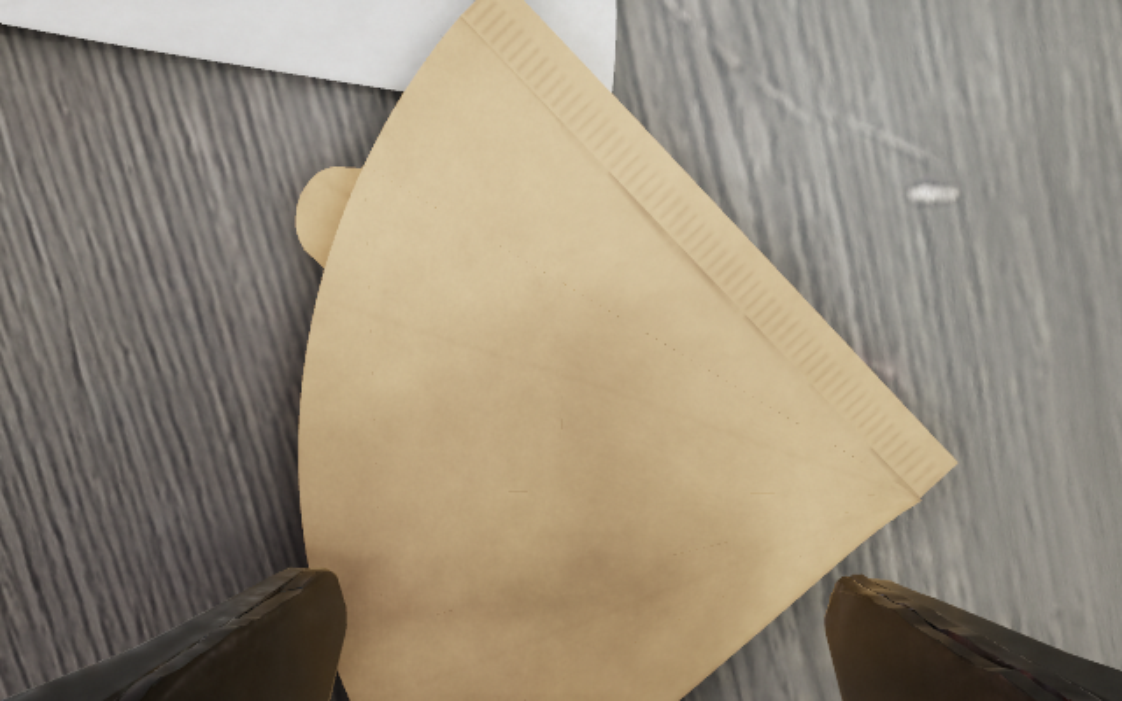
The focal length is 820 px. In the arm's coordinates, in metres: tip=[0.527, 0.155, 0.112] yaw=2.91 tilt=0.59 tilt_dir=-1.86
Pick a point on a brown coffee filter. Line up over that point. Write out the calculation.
Brown coffee filter: pixel (482, 496)
Spot straight below the gripper: (572, 502)
Offset right in the picture ≈ -0.017 m
Offset up in the picture ≈ 0.001 m
Picture right, in the arm's axes = (cos(yaw), sin(yaw)) = (cos(2.91), sin(2.91)) = (-0.973, 0.230)
Picture up, in the arm's axes = (-sin(yaw), cos(yaw)) = (-0.230, -0.973)
Move = offset right * picture right + offset up * picture up = -0.017 * (-0.973, 0.230) + 0.001 * (-0.230, -0.973) = (0.016, -0.005) m
Target = tip + move = (0.527, 0.155) + (0.016, -0.005) = (0.543, 0.150) m
Length of the move = sqrt(0.016^2 + (-0.005)^2) = 0.017 m
Lined up before the move (within 0.02 m)? 0.017 < 0.02, so yes
